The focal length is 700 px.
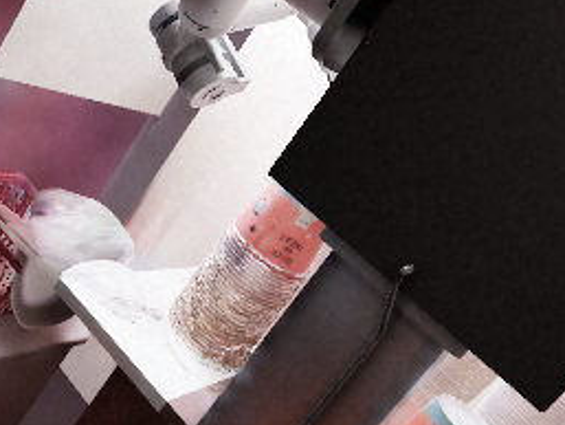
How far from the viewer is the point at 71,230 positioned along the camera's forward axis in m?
1.304

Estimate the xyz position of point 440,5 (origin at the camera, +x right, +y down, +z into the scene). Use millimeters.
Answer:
(122, -160, 544)

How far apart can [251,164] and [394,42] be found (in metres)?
1.172

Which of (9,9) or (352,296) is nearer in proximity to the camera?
(352,296)

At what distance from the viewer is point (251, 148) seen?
1720 millimetres

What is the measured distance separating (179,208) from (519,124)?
1366 millimetres

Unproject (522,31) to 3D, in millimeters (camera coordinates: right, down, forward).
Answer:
(175, -133, 520)

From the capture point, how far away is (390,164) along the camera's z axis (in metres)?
0.559

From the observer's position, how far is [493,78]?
0.528 metres

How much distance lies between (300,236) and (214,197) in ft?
1.986

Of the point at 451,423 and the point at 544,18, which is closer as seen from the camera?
the point at 544,18

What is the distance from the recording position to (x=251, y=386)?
0.633m

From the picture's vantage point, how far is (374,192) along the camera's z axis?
0.564 m

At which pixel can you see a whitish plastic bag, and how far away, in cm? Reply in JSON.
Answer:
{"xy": [62, 236], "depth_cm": 128.9}

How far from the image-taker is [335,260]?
0.601 metres

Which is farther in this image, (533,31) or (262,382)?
(262,382)

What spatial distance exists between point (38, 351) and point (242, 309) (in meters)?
0.469

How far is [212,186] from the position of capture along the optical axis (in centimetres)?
176.7
